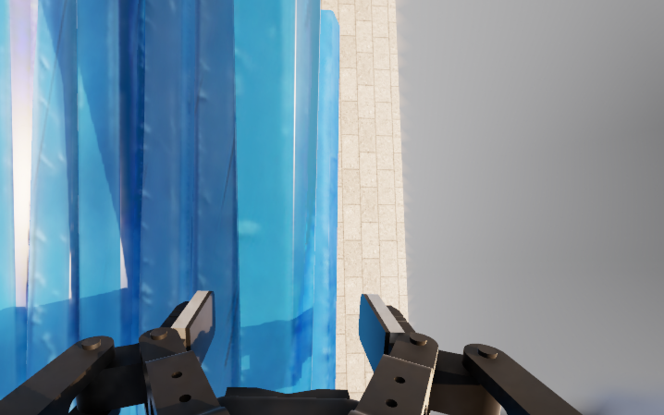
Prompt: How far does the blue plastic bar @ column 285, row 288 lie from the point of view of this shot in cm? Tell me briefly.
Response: Approximately 13.1 centimetres.

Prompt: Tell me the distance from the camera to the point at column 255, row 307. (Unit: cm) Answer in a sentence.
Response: The point at column 255, row 307 sits about 13.0 centimetres away.

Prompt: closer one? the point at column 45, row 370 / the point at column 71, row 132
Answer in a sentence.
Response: The point at column 45, row 370 is nearer the lens.

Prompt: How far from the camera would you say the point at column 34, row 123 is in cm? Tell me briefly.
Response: Somewhere near 16.4 centimetres.

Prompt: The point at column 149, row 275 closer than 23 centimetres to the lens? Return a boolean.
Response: true

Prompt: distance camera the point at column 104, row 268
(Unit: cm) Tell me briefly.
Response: Looks like 15.8 centimetres.

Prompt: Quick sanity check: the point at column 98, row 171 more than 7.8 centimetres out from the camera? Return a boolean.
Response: true

